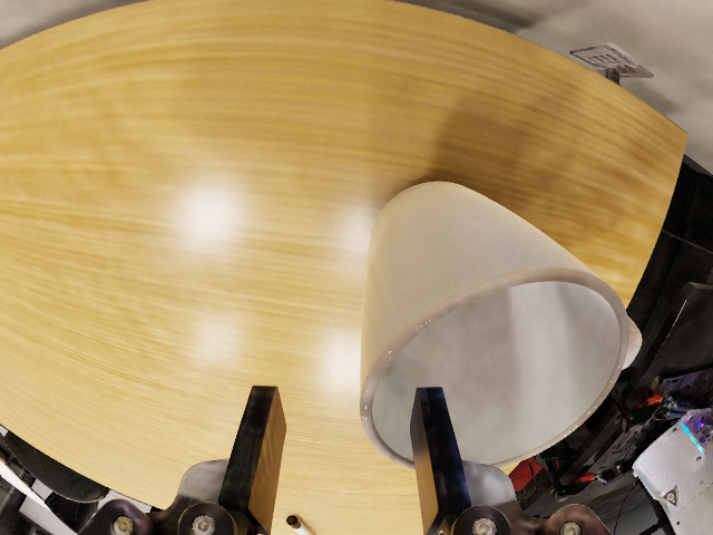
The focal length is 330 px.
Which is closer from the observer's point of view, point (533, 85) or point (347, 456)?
point (533, 85)

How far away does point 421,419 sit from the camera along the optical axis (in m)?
0.076

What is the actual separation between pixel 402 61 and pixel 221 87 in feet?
0.329

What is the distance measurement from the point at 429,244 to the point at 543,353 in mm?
83

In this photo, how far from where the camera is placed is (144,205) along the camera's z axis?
18.4cm

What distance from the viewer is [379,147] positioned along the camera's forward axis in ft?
0.561

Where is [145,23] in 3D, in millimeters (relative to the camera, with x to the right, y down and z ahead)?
(-128, -147, 131)

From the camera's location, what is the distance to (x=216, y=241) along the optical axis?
196mm

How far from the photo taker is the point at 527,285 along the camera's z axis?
0.151 metres

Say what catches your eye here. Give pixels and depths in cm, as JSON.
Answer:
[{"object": "white mug", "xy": [425, 276], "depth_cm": 8.4}]

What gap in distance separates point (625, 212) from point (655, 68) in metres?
0.450

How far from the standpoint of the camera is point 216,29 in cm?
13.8

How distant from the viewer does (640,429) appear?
37.0cm

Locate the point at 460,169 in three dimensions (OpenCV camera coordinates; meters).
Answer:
(0.059, -0.055, 0.175)

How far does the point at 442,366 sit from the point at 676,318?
0.380 meters

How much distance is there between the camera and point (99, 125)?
15.8cm

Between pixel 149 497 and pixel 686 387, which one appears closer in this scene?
pixel 686 387

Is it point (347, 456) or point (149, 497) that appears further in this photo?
point (149, 497)
